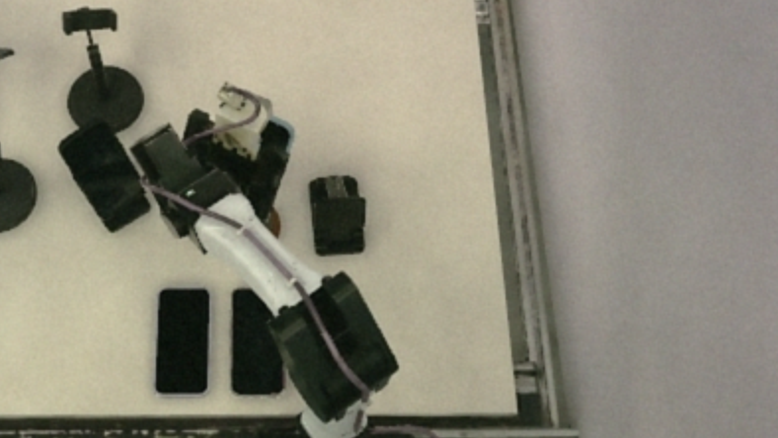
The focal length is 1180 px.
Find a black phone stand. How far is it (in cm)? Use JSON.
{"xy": [346, 216], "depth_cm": 159.8}
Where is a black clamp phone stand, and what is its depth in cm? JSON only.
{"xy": [4, 206], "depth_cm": 166.4}
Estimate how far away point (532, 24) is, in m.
1.76
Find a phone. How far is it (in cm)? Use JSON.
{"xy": [107, 194], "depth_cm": 161.8}
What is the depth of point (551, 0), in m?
1.63
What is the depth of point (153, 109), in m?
1.76
